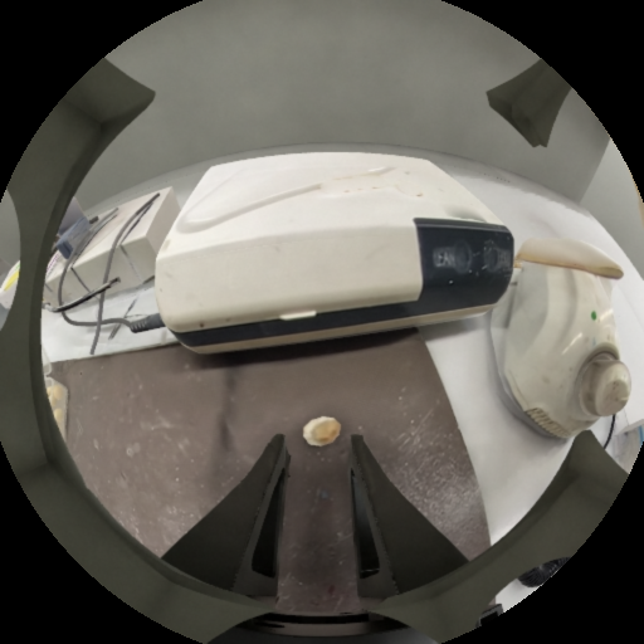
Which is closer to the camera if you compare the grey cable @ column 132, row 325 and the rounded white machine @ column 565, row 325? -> rounded white machine
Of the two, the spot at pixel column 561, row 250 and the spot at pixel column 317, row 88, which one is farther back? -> spot at pixel column 317, row 88
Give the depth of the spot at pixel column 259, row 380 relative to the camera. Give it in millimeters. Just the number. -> 123
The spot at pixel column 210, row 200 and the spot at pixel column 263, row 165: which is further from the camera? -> spot at pixel column 263, row 165
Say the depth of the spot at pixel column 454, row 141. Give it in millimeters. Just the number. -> 393
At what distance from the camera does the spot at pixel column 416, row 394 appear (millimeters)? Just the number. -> 119
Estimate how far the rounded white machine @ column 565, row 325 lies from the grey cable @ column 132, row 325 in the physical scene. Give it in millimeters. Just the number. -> 247
